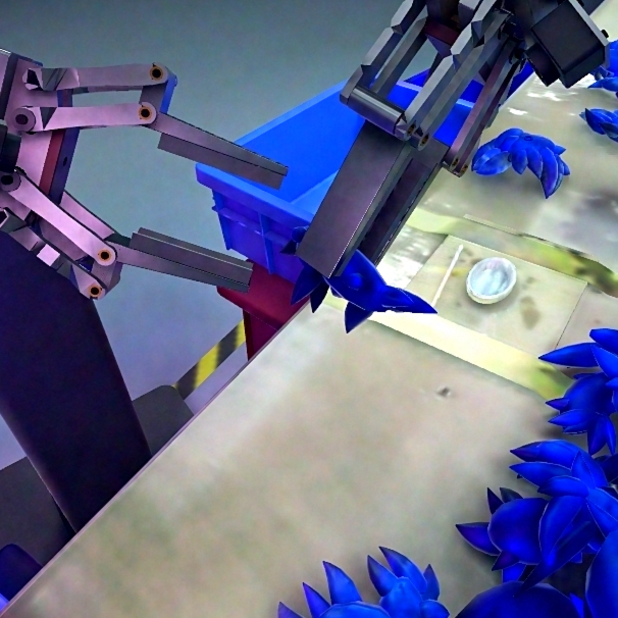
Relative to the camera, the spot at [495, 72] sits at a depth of 257 mm.
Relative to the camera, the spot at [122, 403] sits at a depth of 916 mm.
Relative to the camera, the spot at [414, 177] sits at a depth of 275 mm.
